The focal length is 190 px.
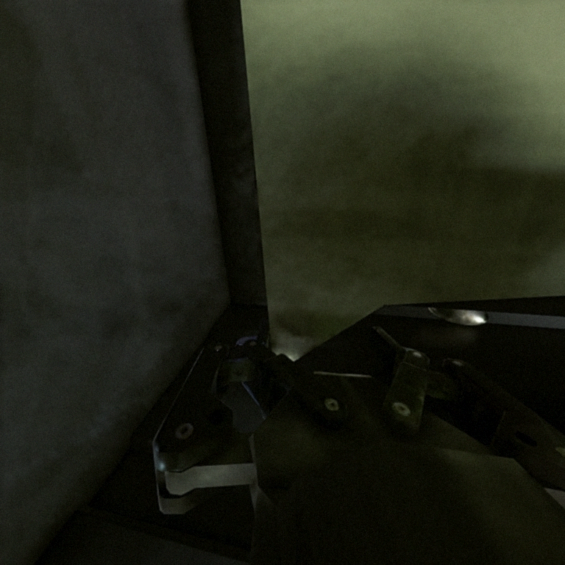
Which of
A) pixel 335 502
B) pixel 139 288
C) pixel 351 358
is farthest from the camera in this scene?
pixel 351 358

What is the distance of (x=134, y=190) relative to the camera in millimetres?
114

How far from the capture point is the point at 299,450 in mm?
59

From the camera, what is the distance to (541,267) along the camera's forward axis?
0.102m

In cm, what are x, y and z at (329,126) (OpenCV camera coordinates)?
(2.4, -8.1, 9.8)

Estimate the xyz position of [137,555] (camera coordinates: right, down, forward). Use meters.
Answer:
(-0.062, 0.117, 0.081)

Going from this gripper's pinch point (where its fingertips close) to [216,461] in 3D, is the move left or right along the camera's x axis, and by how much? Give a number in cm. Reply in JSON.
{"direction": "left", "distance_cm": 5.2}

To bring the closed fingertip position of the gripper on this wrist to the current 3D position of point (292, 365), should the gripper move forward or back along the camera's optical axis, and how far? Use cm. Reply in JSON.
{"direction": "back", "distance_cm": 8.2}

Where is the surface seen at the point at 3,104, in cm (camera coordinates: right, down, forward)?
(-9.6, -6.1, 6.5)

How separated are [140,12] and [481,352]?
0.358m

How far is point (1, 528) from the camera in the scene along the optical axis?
70 mm

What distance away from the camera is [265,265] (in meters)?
0.125

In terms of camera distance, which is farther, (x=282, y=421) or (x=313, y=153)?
(x=313, y=153)

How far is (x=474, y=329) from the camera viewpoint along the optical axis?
20.6 cm

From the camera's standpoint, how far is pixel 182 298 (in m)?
0.161

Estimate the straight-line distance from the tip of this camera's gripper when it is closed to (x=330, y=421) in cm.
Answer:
10.8

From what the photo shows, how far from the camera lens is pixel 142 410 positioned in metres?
0.128

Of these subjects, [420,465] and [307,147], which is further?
[307,147]

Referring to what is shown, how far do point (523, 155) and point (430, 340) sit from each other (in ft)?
0.527

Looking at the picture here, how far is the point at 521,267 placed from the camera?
10.3 cm

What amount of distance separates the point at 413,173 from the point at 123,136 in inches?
6.28

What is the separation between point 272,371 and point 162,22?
0.233 meters

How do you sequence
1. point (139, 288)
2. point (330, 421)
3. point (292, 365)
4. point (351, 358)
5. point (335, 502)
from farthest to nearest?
point (351, 358) → point (139, 288) → point (292, 365) → point (330, 421) → point (335, 502)

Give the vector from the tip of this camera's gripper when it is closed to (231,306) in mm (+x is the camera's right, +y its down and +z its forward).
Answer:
(-100, -8, 83)

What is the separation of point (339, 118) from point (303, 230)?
0.058 meters

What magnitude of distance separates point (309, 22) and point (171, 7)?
0.409 ft

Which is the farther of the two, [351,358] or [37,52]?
[351,358]
